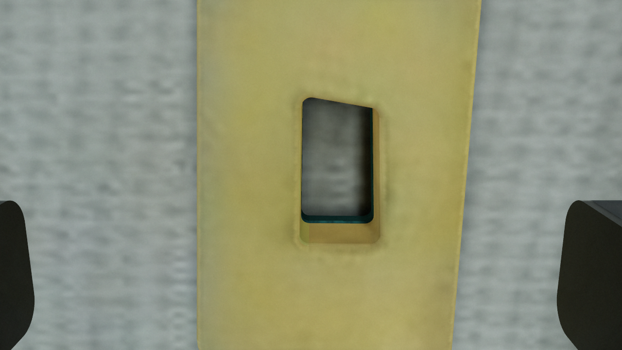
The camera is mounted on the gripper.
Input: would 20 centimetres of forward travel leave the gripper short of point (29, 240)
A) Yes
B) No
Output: B)
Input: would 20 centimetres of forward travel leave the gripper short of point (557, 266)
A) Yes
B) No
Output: B)
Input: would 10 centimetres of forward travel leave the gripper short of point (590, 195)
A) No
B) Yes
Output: A)
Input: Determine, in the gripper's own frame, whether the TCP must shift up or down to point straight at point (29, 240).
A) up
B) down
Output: B)
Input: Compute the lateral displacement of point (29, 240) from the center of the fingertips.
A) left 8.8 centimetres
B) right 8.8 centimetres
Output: A)
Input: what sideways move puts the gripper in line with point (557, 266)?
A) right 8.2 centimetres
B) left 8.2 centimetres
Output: A)
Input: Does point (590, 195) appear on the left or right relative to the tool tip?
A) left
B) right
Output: B)
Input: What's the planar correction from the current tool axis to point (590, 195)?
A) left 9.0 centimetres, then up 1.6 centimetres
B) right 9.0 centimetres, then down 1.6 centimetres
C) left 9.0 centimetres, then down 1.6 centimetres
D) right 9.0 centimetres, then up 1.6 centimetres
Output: B)
